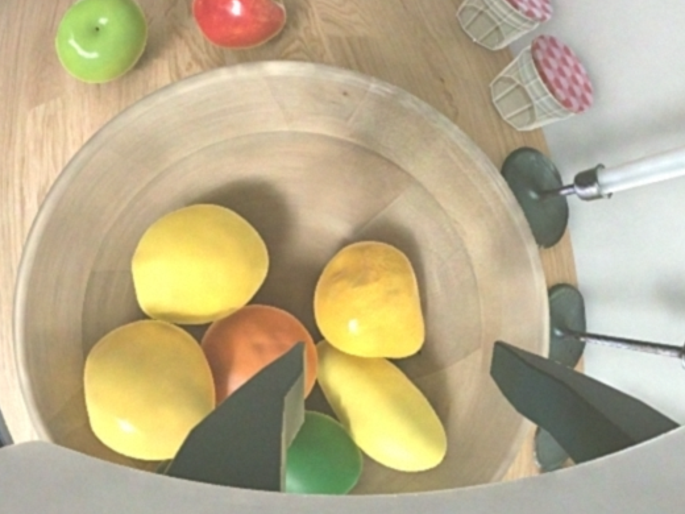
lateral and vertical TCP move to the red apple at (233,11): Left 10cm / up 23cm.
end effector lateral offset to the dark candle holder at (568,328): Right 25cm.
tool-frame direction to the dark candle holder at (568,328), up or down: Down.
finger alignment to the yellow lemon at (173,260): Left 11cm / up 4cm.
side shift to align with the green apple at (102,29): Left 20cm.
